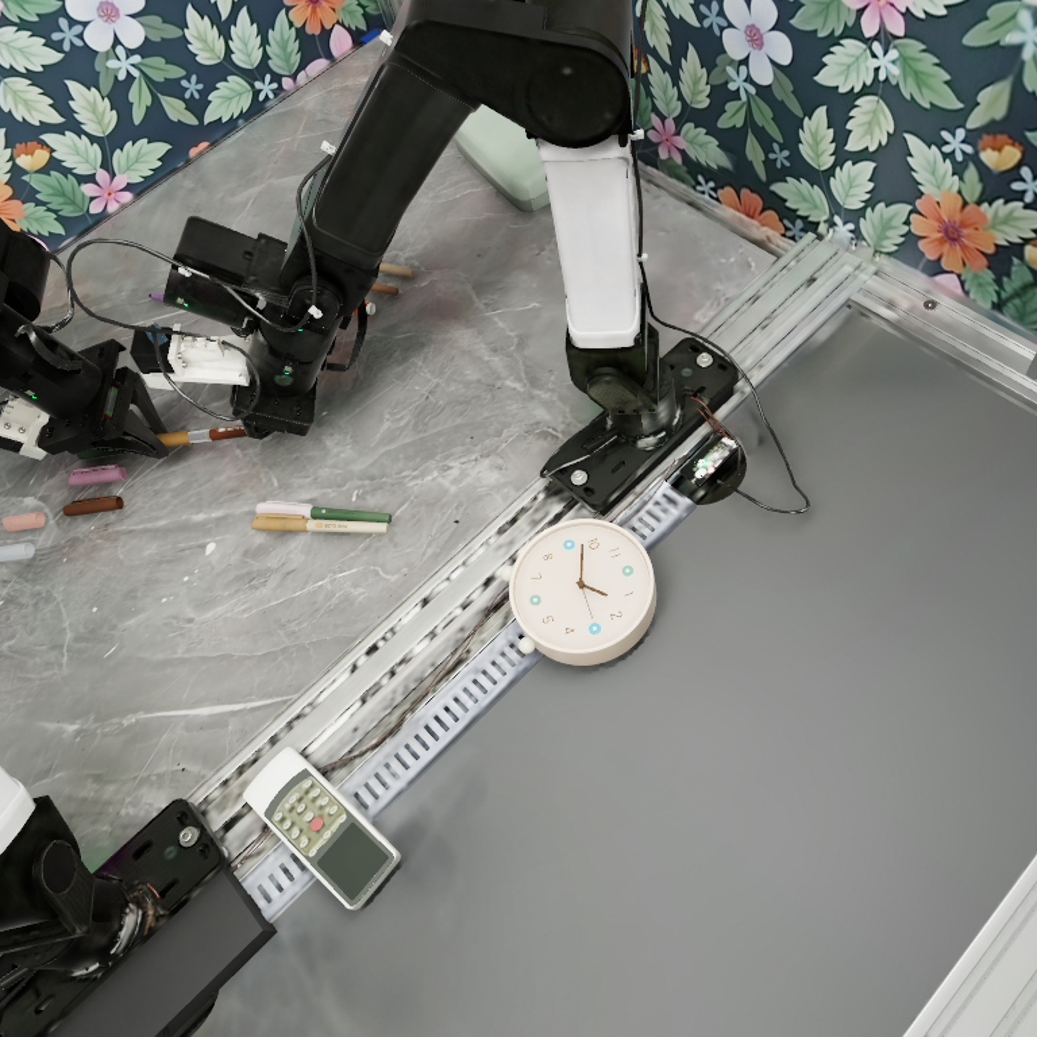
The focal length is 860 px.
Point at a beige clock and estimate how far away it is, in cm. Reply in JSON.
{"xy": [594, 594], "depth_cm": 72.1}
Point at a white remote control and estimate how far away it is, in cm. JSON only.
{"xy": [353, 856], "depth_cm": 66.1}
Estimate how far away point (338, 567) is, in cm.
81.3
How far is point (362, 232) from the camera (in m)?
0.587
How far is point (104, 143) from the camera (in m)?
1.079
